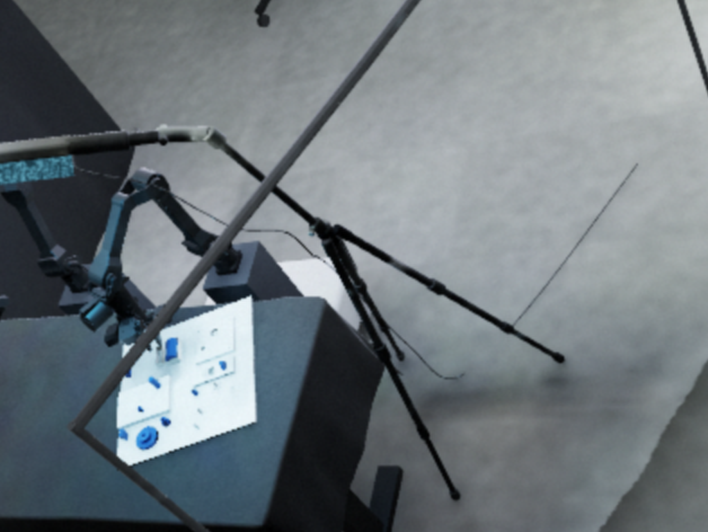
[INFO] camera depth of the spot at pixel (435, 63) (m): 4.40
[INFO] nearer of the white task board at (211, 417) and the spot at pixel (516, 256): white task board at (211, 417)
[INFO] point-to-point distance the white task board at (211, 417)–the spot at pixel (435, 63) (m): 2.06
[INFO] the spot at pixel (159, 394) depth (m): 2.90
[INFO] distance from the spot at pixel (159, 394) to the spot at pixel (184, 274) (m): 1.45
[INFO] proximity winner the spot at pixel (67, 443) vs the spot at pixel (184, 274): spot at pixel (67, 443)
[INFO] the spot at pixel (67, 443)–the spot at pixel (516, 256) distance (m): 1.51
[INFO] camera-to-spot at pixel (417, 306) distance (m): 3.73
